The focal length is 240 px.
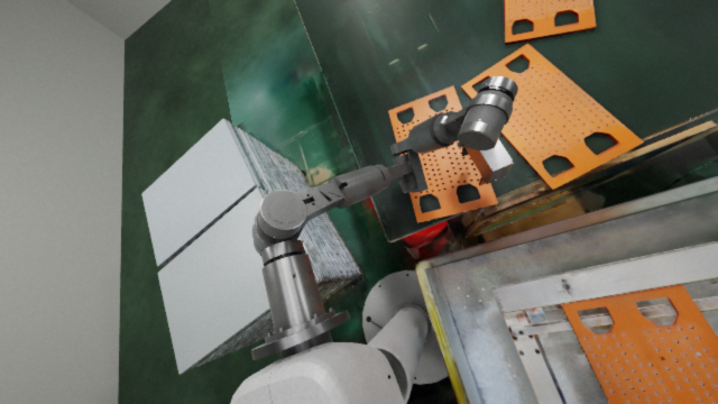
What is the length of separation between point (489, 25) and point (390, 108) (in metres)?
0.450

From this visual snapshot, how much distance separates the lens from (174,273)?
107.4 cm

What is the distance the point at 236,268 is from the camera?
962 mm

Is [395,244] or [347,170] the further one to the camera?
[347,170]

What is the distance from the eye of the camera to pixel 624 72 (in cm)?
68.0

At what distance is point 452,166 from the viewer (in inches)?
30.36

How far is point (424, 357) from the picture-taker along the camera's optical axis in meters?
1.113

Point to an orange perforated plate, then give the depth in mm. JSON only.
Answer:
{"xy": [539, 125], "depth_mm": 713}

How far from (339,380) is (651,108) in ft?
3.304

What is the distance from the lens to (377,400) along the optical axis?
36.5cm

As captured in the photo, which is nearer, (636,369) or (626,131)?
(636,369)

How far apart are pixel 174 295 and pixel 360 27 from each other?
1.455 meters

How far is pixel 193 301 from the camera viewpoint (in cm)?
99.8

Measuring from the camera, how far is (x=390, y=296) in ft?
4.025

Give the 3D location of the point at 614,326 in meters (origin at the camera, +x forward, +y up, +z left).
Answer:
(0.588, -0.309, -0.635)

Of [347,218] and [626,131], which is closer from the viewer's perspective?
[626,131]

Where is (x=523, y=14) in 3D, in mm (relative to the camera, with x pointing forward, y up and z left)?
(811, 645, -565)

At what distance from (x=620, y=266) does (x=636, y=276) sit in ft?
0.111
